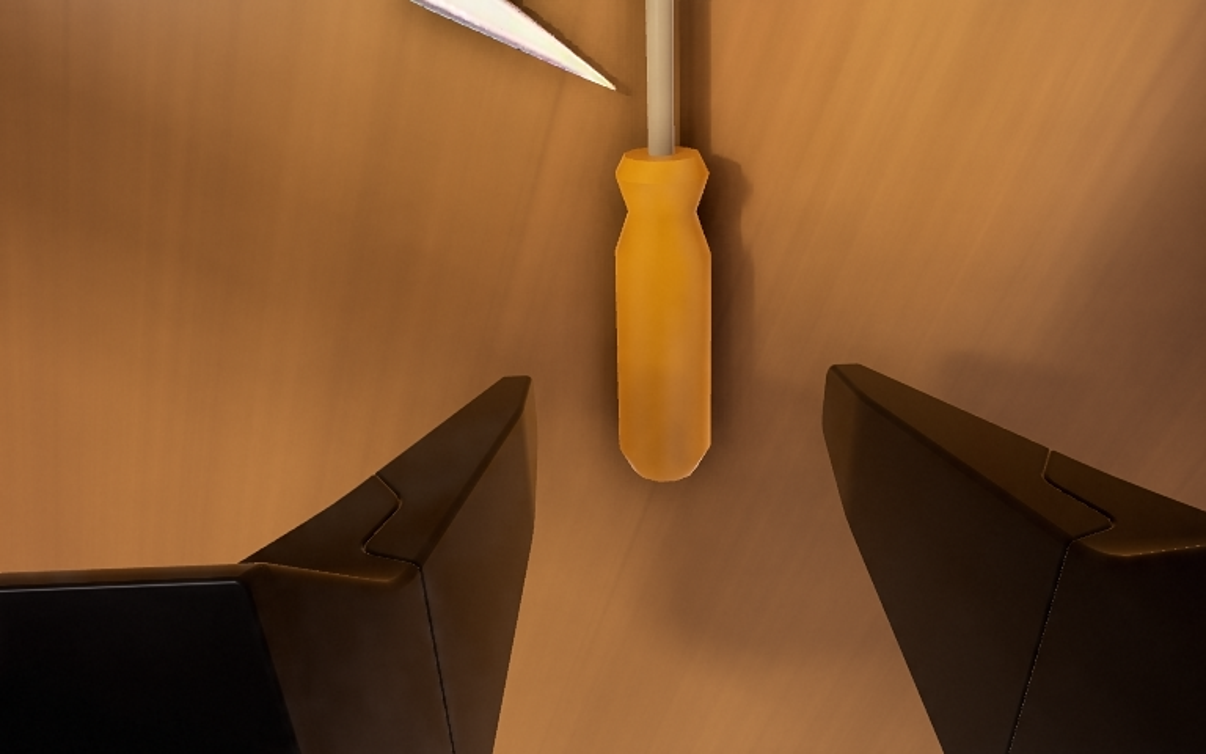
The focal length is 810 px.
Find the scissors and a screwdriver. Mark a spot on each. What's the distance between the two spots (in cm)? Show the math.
Scissors: at (481, 13), depth ~ 12.0 cm
Screwdriver: at (668, 222), depth ~ 12.6 cm
Offset across the image ~ 4.1 cm
Depth offset = 12.6 - 12.0 = 0.6 cm
Distance = sqrt(offset across the image**2 + depth offset**2) = sqrt(4.1**2 + 0.6**2) = 4.1 cm
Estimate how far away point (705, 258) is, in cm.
13.0
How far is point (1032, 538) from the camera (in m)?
0.067
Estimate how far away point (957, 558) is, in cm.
7.9
